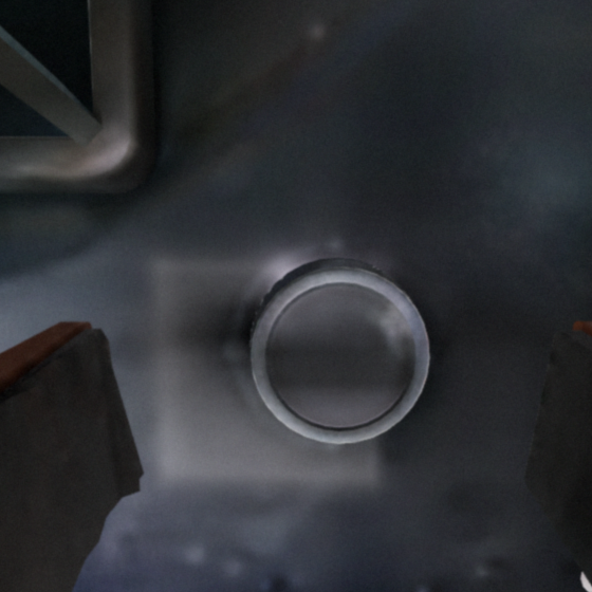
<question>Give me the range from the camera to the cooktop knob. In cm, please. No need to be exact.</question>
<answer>Depth: 10 centimeters.</answer>
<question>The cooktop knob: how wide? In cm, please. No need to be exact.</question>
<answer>roughly 4 centimeters</answer>
